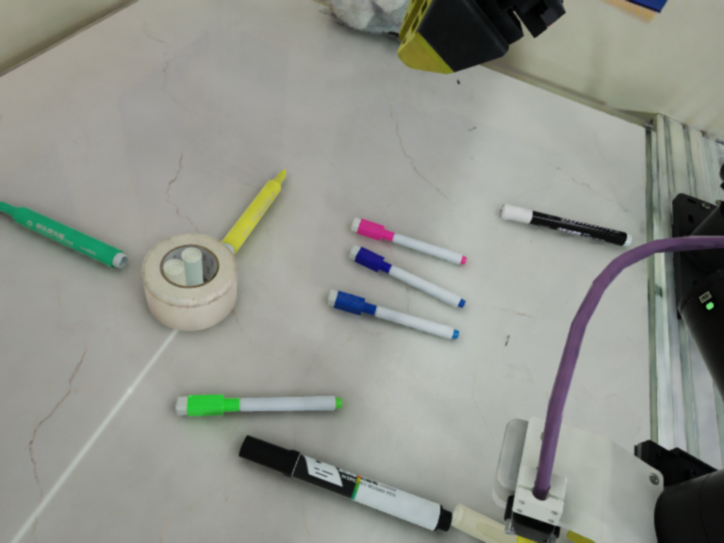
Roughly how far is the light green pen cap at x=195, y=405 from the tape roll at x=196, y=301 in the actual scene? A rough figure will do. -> 0.07 m
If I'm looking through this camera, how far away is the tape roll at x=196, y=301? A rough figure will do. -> 0.38 m
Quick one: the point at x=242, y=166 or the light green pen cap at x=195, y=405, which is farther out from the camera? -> the point at x=242, y=166
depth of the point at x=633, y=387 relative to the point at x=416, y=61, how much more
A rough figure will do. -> 0.11 m
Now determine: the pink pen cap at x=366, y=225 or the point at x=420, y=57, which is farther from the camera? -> the pink pen cap at x=366, y=225
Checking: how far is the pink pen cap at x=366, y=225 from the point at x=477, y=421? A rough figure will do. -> 0.21 m
